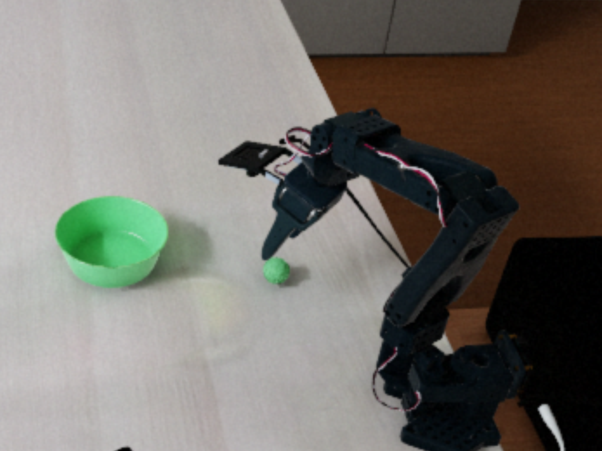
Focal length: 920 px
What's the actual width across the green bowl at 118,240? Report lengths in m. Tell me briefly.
Maybe 0.11m.
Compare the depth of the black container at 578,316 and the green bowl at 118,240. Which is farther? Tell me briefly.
The black container.
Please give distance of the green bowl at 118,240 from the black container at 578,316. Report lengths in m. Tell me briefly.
roughly 1.00m
